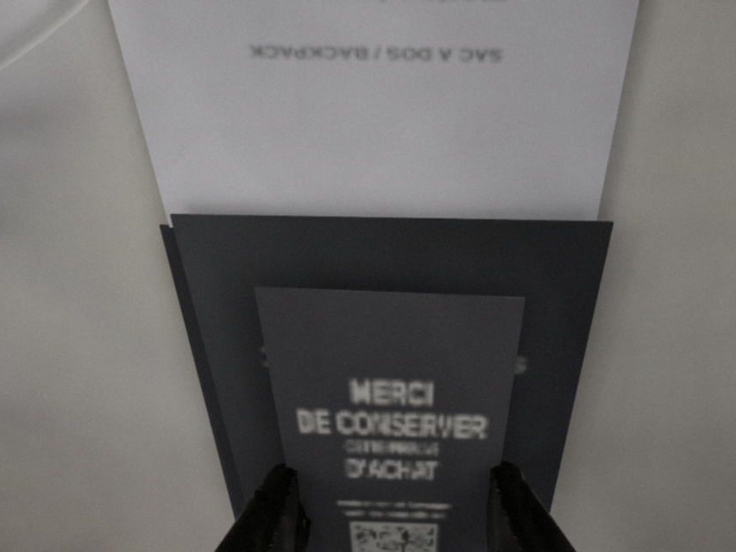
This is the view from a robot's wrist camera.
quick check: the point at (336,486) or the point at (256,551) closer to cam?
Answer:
point at (256,551)
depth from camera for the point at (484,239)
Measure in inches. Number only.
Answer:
3.4
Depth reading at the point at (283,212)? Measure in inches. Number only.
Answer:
3.6
